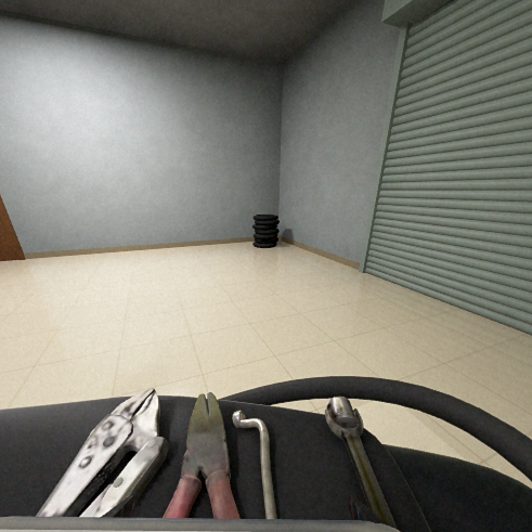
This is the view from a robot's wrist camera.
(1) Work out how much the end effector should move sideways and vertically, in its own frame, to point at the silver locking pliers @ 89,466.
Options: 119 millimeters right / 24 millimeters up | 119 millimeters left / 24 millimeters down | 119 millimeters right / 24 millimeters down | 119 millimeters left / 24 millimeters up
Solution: 119 millimeters left / 24 millimeters down
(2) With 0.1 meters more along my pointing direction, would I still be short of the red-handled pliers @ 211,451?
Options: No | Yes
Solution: No
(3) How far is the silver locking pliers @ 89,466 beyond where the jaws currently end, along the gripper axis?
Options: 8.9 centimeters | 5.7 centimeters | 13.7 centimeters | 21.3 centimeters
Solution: 5.7 centimeters
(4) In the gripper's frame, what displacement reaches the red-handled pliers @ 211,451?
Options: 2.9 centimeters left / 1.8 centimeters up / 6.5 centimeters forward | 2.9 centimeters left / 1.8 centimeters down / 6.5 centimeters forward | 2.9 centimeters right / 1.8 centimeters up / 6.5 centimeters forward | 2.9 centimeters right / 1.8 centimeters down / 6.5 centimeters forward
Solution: 2.9 centimeters left / 1.8 centimeters down / 6.5 centimeters forward
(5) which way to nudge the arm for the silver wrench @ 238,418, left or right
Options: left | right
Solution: left
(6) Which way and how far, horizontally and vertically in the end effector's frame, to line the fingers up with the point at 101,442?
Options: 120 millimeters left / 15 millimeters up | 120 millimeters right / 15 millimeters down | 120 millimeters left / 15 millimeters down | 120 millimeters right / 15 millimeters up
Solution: 120 millimeters left / 15 millimeters down
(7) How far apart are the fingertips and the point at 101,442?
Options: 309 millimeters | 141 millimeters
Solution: 141 millimeters
